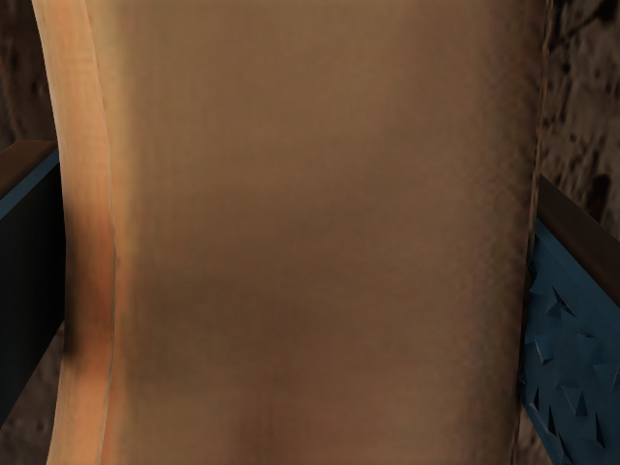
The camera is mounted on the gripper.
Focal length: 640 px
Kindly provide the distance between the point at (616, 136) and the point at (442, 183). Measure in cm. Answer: ~21.2 centimetres
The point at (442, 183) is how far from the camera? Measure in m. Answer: Roughly 0.066 metres from the viewpoint.
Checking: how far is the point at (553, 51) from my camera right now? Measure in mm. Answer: The camera is 240 millimetres from the point at (553, 51).
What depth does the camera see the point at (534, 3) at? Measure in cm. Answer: 6.4 centimetres or so.
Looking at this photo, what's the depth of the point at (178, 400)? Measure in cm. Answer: That's 6.9 centimetres.
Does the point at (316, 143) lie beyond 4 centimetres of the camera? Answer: Yes
